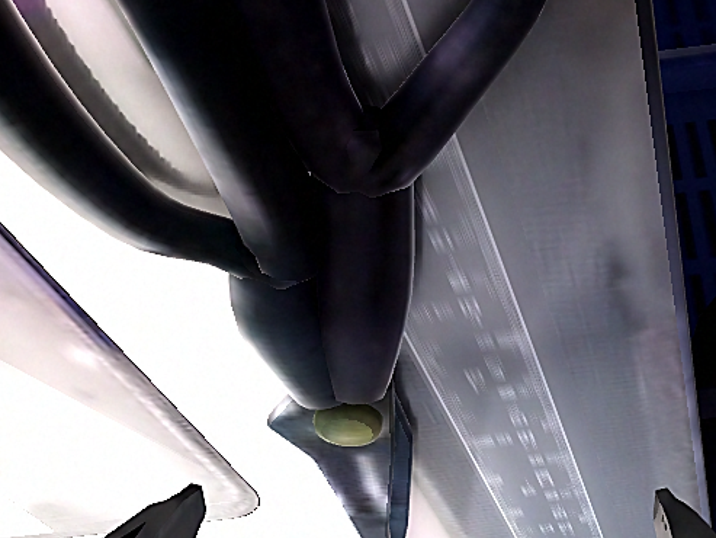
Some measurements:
estimated depth of point (131, 19): 11.4 centimetres
range to point (19, 125): 12.9 centimetres
point (70, 521) depth: 26.0 centimetres
Euclidean point (241, 47)–point (131, 19): 1.4 centimetres
